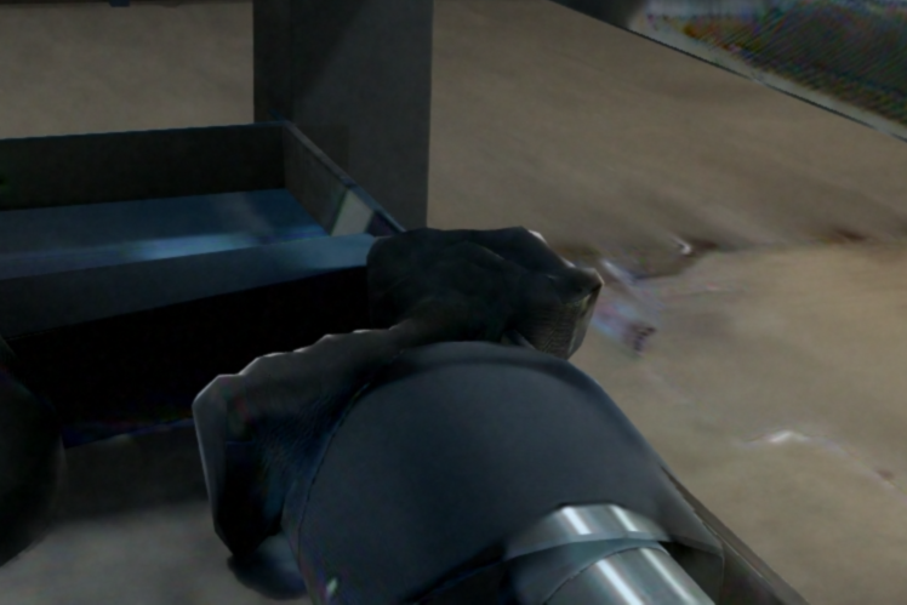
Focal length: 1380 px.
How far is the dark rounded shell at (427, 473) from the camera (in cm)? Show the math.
Real size ~ 12.8 cm
Opposite edges: (286, 496), (646, 439)
Size in the image = sqrt((646 - 286)**2 + (496 - 439)**2) = 364 px
Depth = focal length * real size / size in the image = 1380 * 12.8 / 364 = 48.5 cm
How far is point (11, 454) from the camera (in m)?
0.484
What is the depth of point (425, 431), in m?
0.472
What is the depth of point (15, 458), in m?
0.485
